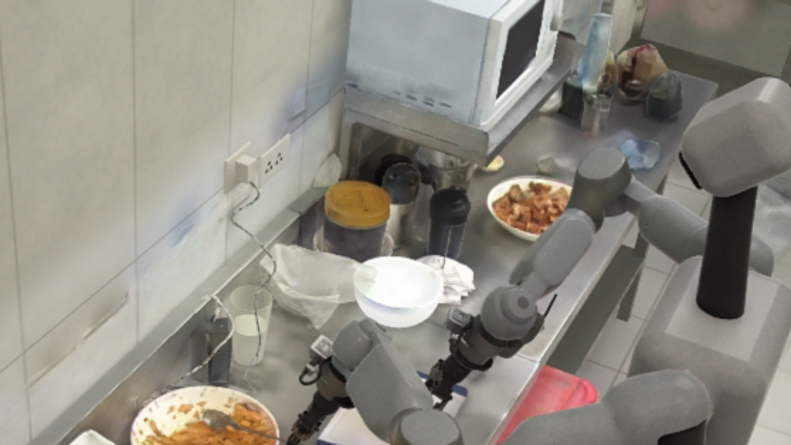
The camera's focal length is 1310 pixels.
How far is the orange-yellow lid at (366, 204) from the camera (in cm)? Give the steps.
Real size ≈ 14.1 cm
Edges: (324, 204), (391, 204)
Apparent size = 391 - 324 = 67 px
Depth = focal length × real size / apparent size = 1310 × 14.1 / 67 = 275.7 cm
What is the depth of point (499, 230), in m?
3.043
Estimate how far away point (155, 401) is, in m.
2.383
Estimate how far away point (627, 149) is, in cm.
337.6
